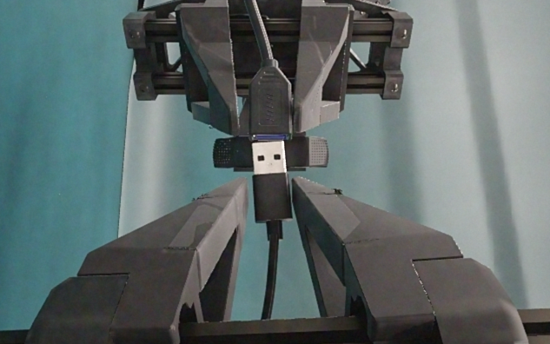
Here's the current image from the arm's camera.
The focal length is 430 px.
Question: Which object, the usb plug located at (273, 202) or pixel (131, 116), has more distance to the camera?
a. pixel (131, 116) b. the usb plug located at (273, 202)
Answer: a. pixel (131, 116)

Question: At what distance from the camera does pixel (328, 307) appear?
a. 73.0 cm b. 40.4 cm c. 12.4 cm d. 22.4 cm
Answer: c. 12.4 cm

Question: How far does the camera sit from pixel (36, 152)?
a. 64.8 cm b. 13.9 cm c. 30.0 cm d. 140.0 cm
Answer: c. 30.0 cm

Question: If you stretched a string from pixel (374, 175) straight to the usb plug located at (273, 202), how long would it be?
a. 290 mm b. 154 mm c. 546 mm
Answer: c. 546 mm

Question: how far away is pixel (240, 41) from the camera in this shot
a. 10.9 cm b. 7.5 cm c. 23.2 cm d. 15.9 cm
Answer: c. 23.2 cm

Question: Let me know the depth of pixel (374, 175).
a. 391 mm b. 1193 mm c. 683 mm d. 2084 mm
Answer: c. 683 mm

